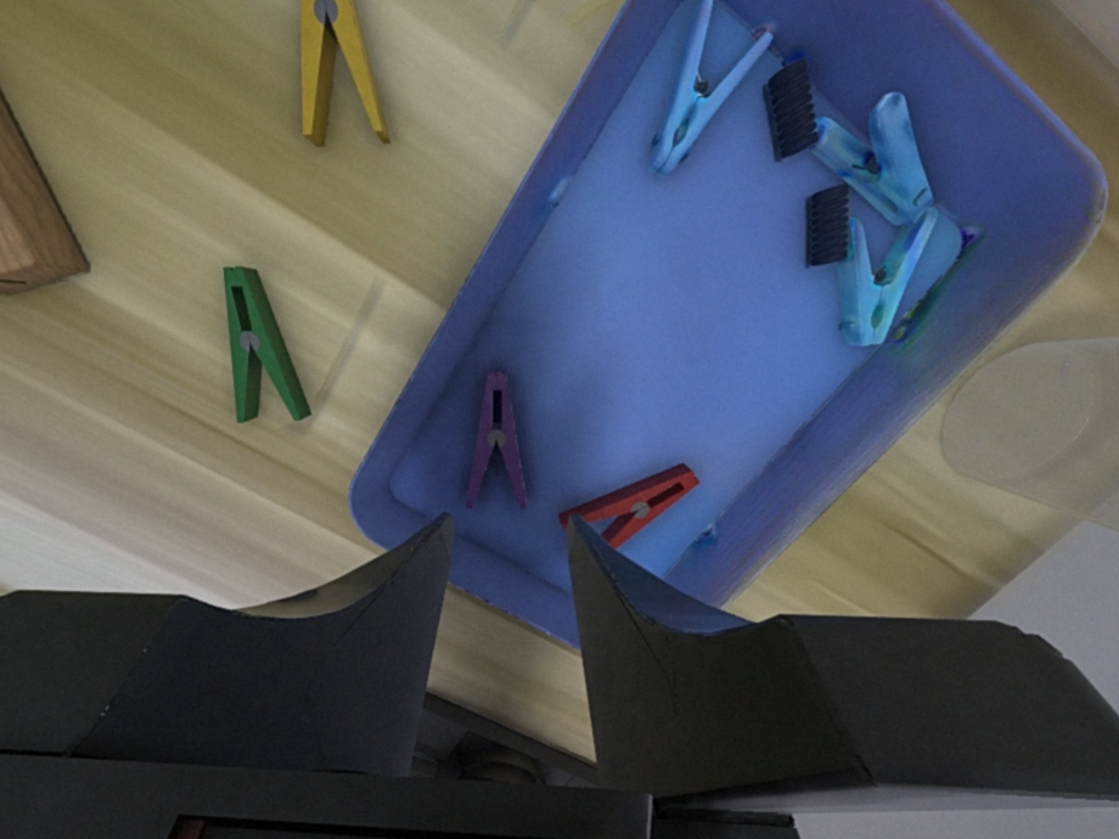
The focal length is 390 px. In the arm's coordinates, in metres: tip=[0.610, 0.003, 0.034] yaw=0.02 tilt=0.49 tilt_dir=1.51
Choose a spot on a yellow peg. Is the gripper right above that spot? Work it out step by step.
Yellow peg: pixel (333, 18)
Spot straight below the gripper: (508, 457)
Gap right in the picture ≈ -0.063 m
Gap up in the picture ≈ 0.171 m
Picture right, in the arm's axes = (cos(yaw), sin(yaw)) = (cos(0.02), sin(0.02)) = (1.000, 0.020)
Picture up, in the arm's axes = (-sin(yaw), cos(yaw)) = (-0.020, 1.000)
Move = gap right * picture right + gap up * picture up = -0.063 * (1.000, 0.020) + 0.171 * (-0.020, 1.000) = (-0.066, 0.170) m
Target = tip + move = (0.610, 0.003) + (-0.066, 0.170) = (0.544, 0.173) m
Distance to move = sqrt((-0.066)^2 + 0.170^2) = 0.182 m
Lined up (within 0.02 m)? 0.182 >= 0.02, so no
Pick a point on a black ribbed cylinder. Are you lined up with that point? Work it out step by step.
Black ribbed cylinder: pixel (793, 138)
Spot straight below the gripper: (508, 457)
Gap right in the picture ≈ 0.112 m
Gap up in the picture ≈ 0.131 m
Picture right, in the arm's axes = (cos(yaw), sin(yaw)) = (cos(0.02), sin(0.02)) = (1.000, 0.020)
Picture up, in the arm's axes = (-sin(yaw), cos(yaw)) = (-0.020, 1.000)
Move = gap right * picture right + gap up * picture up = 0.112 * (1.000, 0.020) + 0.131 * (-0.020, 1.000) = (0.109, 0.133) m
Target = tip + move = (0.610, 0.003) + (0.109, 0.133) = (0.719, 0.136) m
Distance to move = sqrt(0.109^2 + 0.133^2) = 0.172 m
Lined up (within 0.02 m)? 0.172 >= 0.02, so no
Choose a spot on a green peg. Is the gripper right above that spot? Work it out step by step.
Green peg: pixel (266, 349)
Spot straight below the gripper: (508, 457)
Gap right in the picture ≈ -0.111 m
Gap up in the picture ≈ 0.052 m
Picture right, in the arm's axes = (cos(yaw), sin(yaw)) = (cos(0.02), sin(0.02)) = (1.000, 0.020)
Picture up, in the arm's axes = (-sin(yaw), cos(yaw)) = (-0.020, 1.000)
Move = gap right * picture right + gap up * picture up = -0.111 * (1.000, 0.020) + 0.052 * (-0.020, 1.000) = (-0.112, 0.050) m
Target = tip + move = (0.610, 0.003) + (-0.112, 0.050) = (0.498, 0.053) m
Distance to move = sqrt((-0.112)^2 + 0.050^2) = 0.123 m
Lined up (within 0.02 m)? 0.123 >= 0.02, so no
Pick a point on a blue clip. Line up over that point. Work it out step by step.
Blue clip: pixel (898, 178)
Spot straight below the gripper: (508, 457)
Gap right in the picture ≈ 0.148 m
Gap up in the picture ≈ 0.114 m
Picture right, in the arm's axes = (cos(yaw), sin(yaw)) = (cos(0.02), sin(0.02)) = (1.000, 0.020)
Picture up, in the arm's axes = (-sin(yaw), cos(yaw)) = (-0.020, 1.000)
Move = gap right * picture right + gap up * picture up = 0.148 * (1.000, 0.020) + 0.114 * (-0.020, 1.000) = (0.146, 0.117) m
Target = tip + move = (0.610, 0.003) + (0.146, 0.117) = (0.756, 0.120) m
Distance to move = sqrt(0.146^2 + 0.117^2) = 0.187 m
Lined up before the move (within 0.02 m)? 0.187 >= 0.02, so no
